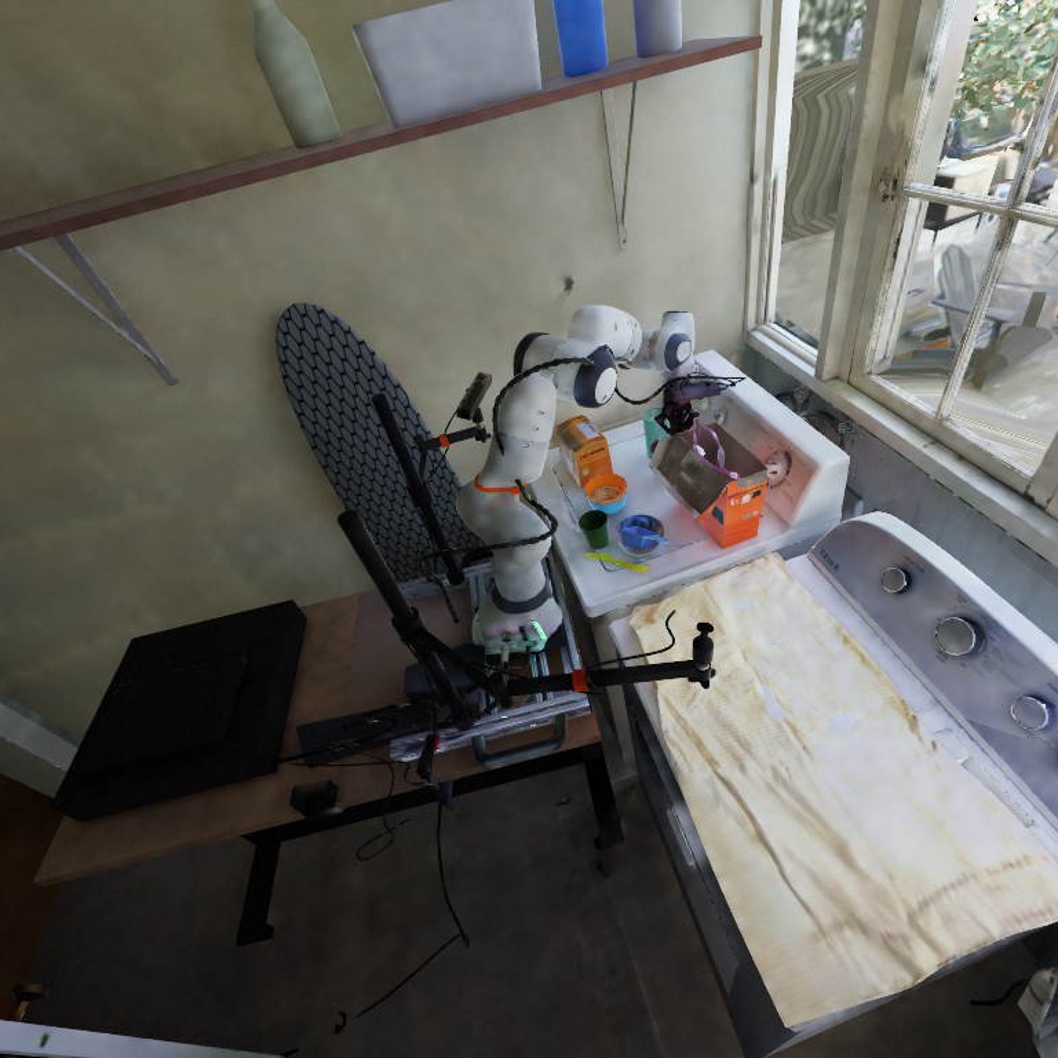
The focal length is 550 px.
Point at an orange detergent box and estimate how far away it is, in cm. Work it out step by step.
Pixel: (737, 522)
Edges: (675, 433), (758, 525)
Apparent size = √((758 - 675)² + (525 - 433)²) = 124 px
Actual size ≈ 30.6 cm
Depth = focal length × actual size / apparent size = 550 × 30.6 / 124 = 135.7 cm
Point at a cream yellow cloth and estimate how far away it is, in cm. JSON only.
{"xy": [854, 869], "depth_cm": 84.9}
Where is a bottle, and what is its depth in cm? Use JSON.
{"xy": [294, 104], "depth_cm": 103.1}
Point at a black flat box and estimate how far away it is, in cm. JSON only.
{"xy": [170, 776], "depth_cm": 114.5}
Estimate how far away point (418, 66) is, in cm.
99.0
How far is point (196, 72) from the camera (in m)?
1.083
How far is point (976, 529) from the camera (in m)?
1.174
